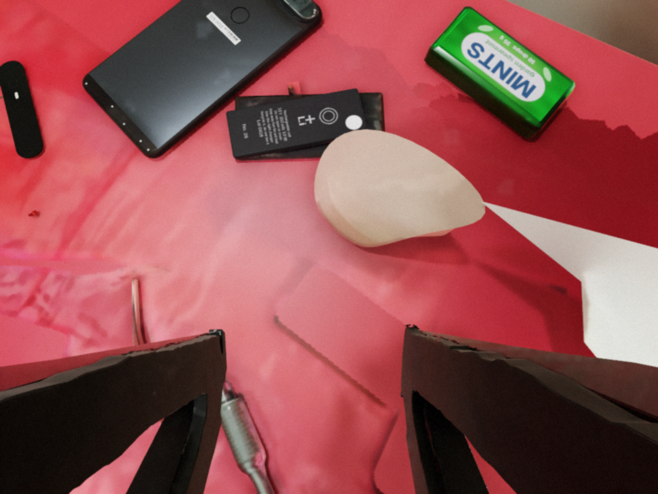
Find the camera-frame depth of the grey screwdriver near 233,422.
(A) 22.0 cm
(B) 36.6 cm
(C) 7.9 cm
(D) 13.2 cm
A
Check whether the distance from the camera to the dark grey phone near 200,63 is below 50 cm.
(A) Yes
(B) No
A
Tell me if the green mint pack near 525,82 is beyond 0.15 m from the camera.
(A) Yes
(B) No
A
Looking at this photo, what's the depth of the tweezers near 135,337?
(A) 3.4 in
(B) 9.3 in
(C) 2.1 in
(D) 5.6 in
B
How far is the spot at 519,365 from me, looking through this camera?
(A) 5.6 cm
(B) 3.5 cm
B
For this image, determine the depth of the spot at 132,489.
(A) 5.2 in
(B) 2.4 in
B
